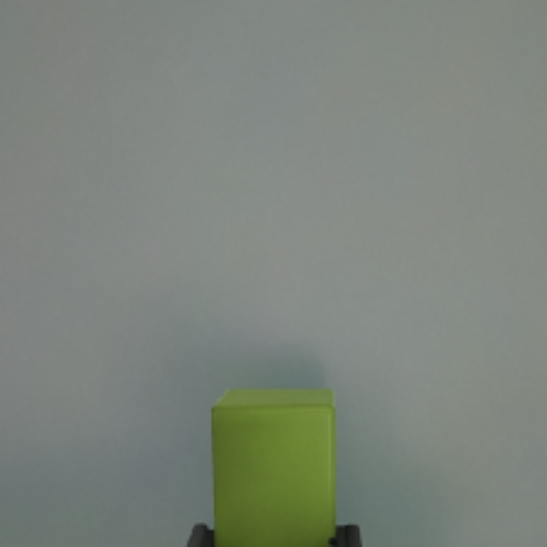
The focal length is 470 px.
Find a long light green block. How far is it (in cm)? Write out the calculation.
Pixel: (258, 531)
Endpoints: (213, 512), (334, 512)
Size in the image = 334 - 213 = 121 px
Actual size ~ 2.8 cm
Distance = focal length * actual size / size in the image = 470 * 2.8 / 121 = 10.9 cm
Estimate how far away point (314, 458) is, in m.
0.108
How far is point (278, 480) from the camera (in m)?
0.109
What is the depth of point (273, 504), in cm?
11.0
